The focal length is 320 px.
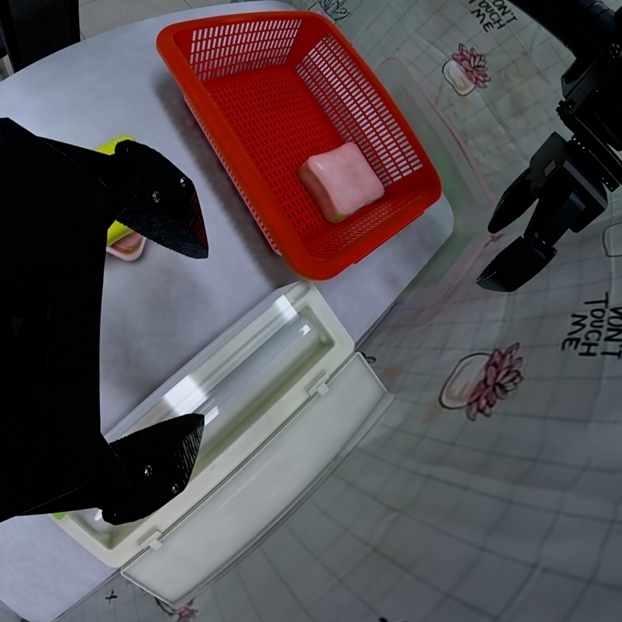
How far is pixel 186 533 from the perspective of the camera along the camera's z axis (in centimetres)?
22.2

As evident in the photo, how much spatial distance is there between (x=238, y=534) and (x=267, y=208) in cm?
29.8

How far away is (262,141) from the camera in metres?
0.362

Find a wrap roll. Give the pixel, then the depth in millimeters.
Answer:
(274, 372), 287 millimeters

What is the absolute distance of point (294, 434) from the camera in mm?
281

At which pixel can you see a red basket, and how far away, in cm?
(310, 267), 26.3 cm

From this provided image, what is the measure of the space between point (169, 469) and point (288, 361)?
18.2 centimetres

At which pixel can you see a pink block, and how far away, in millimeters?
(339, 179), 369 millimeters

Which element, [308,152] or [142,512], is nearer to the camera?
[142,512]

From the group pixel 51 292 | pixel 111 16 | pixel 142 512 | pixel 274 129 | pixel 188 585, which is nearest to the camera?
pixel 51 292

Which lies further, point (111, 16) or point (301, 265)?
point (111, 16)

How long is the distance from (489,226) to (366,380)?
23.5 cm

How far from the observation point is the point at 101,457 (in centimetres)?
7.8

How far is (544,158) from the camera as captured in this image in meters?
0.201

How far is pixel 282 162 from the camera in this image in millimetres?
373

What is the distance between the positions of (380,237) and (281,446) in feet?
0.728

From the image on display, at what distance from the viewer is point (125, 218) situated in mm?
119

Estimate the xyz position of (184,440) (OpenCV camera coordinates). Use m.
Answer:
(-0.060, 0.062, 0.134)

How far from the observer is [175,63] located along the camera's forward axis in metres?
0.217

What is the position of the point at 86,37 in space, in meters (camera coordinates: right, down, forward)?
(-1.048, -1.275, 0.802)
